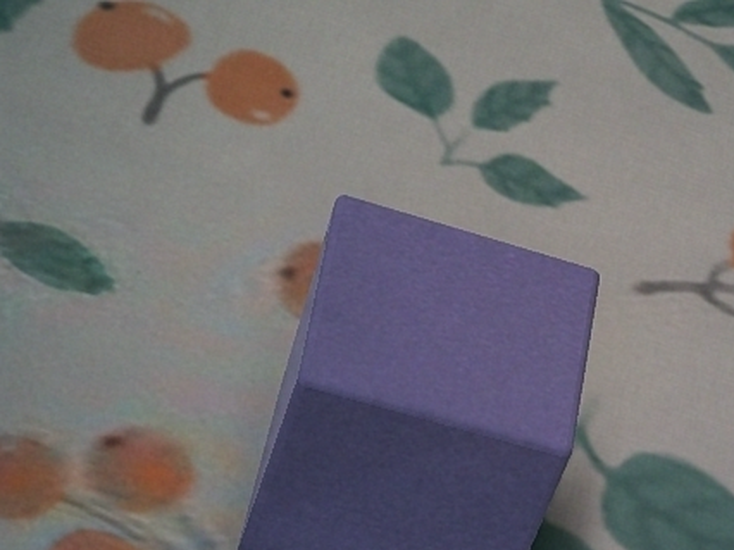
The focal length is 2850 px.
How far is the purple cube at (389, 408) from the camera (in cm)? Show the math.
True span ≈ 5.6 cm
Edges: (282, 377), (568, 461)
Span in the image = √((568 - 282)² + (461 - 377)²) = 298 px
Distance from the camera = focal length × true span / span in the image = 2850 × 5.6 / 298 = 53.6 cm
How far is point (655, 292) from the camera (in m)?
0.624
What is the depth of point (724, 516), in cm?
58.0
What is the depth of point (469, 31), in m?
0.673
